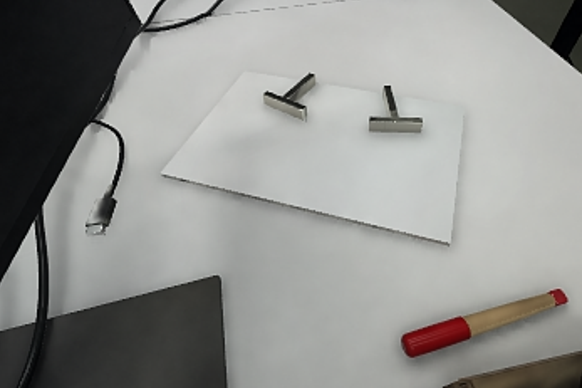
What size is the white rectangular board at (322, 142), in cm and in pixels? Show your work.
Real size ≈ 29.3 cm
Endpoints: (208, 114), (457, 175)
Size in pixels = √((457 - 208)² + (175 - 114)²) = 256 px
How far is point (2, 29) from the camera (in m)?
0.14
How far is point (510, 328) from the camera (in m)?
0.24
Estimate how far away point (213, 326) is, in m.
0.24
